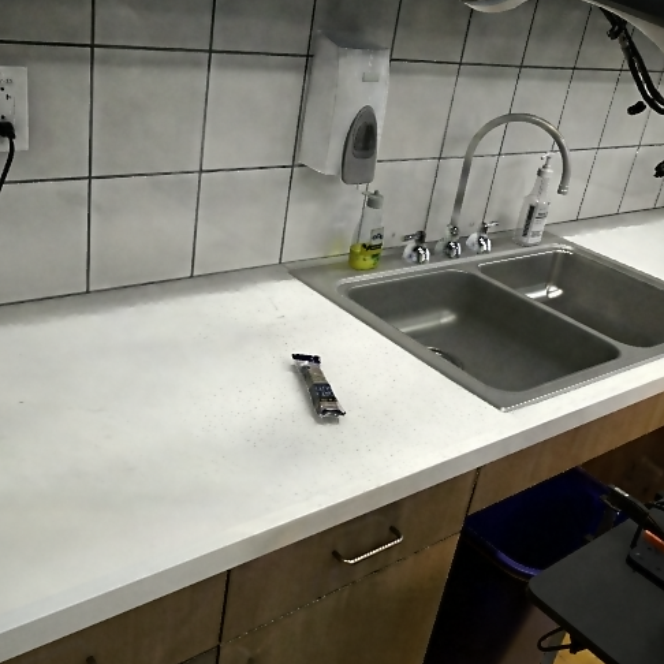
1. From the camera's point of view, which is nearer: the low door at (332, 659) or the dispenser at (362, 148)?
low door
2. From this vantage point, how far off is the dish soap bottle at (365, 235) in metres? A rough figure will do.
1.5
3. checking depth order, the socket at (10, 103) or the faucet spout at (491, 126) nearer the camera?
socket
4. Give me the depth of pixel (473, 222). [metres] A rough figure will do.
1.9
5. Say which is more distant from the camera: pixel (185, 334) or pixel (498, 286).
pixel (498, 286)
6. Can you tell how much farther the camera is from the pump bottle at (537, 196) than from pixel (320, 612) in metres? A rough figure will do.
0.8
7. what depth is pixel (108, 403) at
[metres] A rough figure will do.
1.0
